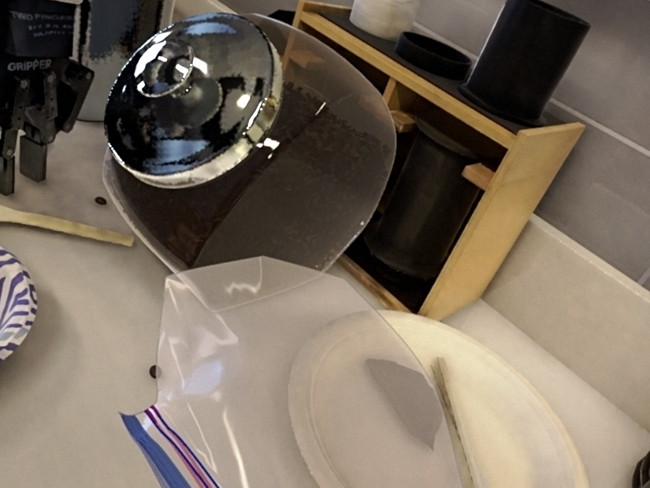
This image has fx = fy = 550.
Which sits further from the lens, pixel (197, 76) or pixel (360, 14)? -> Pixel (360, 14) is more distant.
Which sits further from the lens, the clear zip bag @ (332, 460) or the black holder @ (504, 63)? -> The black holder is more distant.
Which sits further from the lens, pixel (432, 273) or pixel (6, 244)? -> Pixel (432, 273) is more distant.
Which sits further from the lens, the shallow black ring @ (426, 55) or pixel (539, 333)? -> Pixel (539, 333) is more distant.
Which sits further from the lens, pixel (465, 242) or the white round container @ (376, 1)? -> The white round container @ (376, 1) is more distant.
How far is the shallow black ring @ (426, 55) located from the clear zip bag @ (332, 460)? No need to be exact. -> I get 34 cm.
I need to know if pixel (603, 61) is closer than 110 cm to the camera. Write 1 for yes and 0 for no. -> 1
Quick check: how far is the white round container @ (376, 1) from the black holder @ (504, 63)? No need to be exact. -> About 15 cm.
